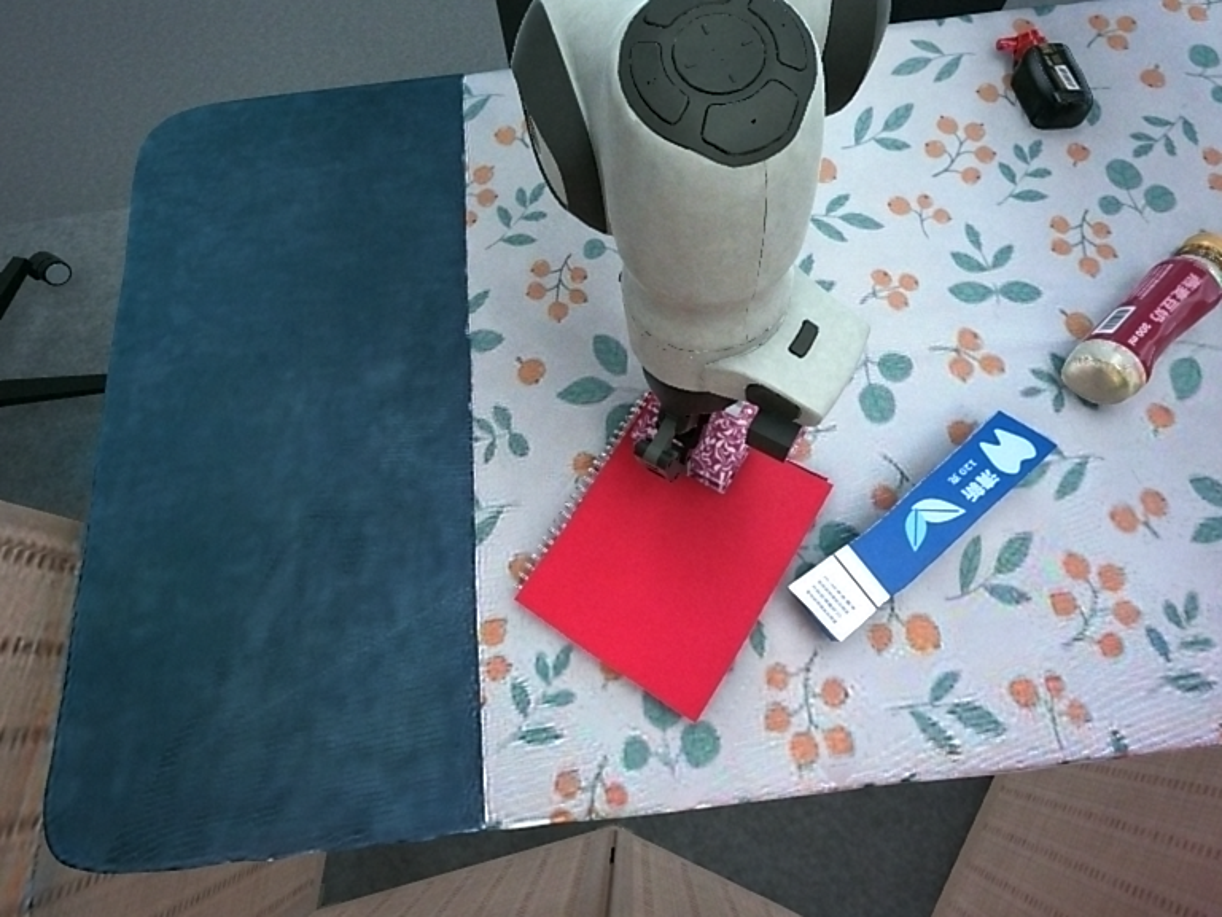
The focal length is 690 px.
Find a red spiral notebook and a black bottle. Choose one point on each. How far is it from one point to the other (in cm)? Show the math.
Red spiral notebook: at (699, 585), depth ≈ 52.6 cm
Black bottle: at (1038, 70), depth ≈ 65.2 cm
Difference across the image ≈ 57.6 cm
Depth difference = 65.2 − 52.6 = 12.6 cm
Distance = √(difference across the image² + depth difference²) = √(57.6² + 12.6²) = 59.0 cm
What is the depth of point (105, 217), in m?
1.570
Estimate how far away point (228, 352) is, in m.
0.626
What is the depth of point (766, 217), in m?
0.255
